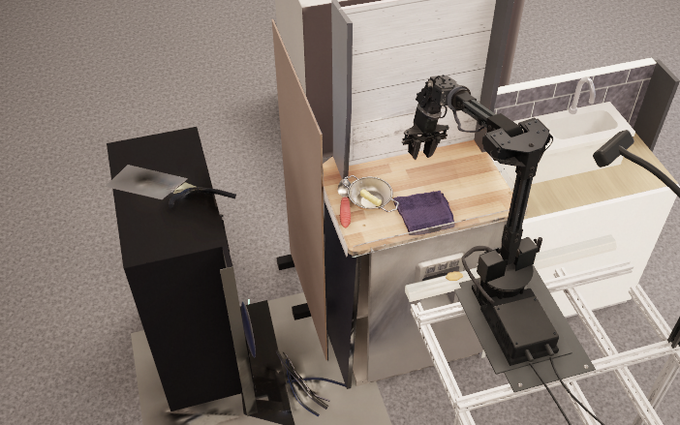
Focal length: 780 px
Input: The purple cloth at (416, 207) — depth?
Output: 5.5 feet
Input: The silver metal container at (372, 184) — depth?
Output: 5.6 feet
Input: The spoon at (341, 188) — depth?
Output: 5.7 feet
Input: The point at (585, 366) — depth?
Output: 4.6 feet
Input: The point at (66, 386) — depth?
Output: 6.8 feet
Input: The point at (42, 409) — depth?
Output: 6.7 feet
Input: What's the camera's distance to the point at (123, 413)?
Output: 6.6 feet
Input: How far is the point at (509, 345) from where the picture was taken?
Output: 4.6 feet
